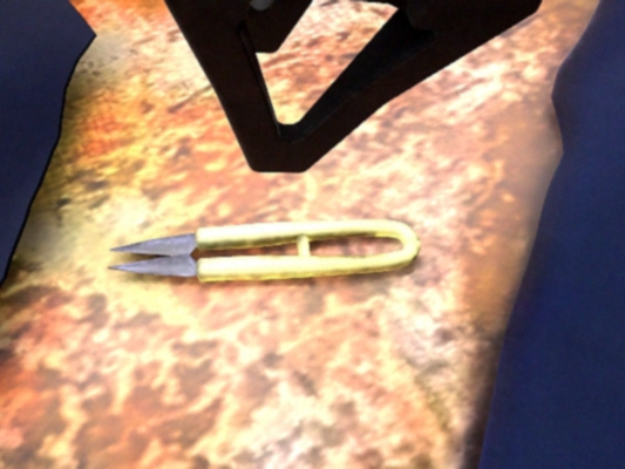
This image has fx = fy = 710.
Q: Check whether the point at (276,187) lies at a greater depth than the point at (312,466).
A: Yes.
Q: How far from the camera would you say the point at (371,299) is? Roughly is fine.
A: 0.24 m.
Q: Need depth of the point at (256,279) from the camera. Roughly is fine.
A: 0.24 m.
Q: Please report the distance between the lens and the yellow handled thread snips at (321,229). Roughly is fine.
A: 0.25 m.
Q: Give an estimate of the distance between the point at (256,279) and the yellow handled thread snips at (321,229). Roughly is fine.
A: 0.03 m.
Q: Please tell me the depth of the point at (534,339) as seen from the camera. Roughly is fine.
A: 0.22 m.
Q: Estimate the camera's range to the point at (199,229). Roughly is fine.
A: 0.25 m.
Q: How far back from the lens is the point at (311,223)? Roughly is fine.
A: 0.25 m.
